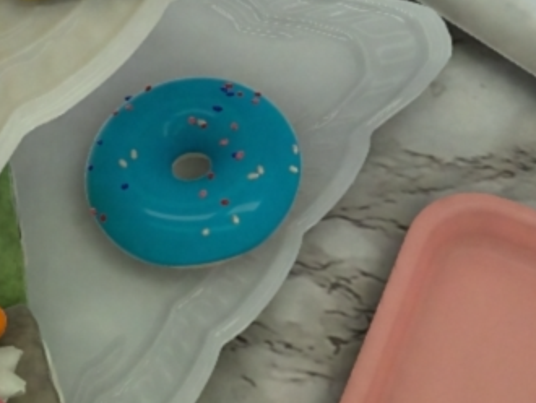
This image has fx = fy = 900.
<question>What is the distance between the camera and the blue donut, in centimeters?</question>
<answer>25.9 centimeters.</answer>
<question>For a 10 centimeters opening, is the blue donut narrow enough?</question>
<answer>Yes.</answer>
